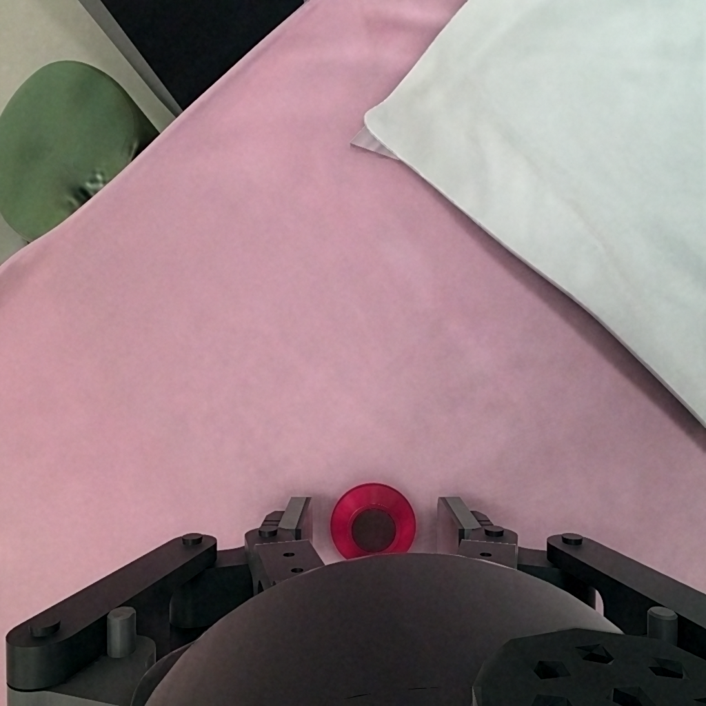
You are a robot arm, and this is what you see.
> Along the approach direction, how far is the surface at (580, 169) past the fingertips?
7 mm
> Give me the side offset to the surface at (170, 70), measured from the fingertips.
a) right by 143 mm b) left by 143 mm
b)
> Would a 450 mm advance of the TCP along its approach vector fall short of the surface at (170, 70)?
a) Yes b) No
b)
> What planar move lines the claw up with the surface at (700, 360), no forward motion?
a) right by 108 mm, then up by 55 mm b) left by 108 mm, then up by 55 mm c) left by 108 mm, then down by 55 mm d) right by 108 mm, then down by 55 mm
a)
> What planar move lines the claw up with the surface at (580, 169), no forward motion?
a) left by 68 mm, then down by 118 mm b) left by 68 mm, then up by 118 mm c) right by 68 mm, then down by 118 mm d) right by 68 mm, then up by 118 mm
d)
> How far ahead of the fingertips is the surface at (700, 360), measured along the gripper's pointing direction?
6 mm
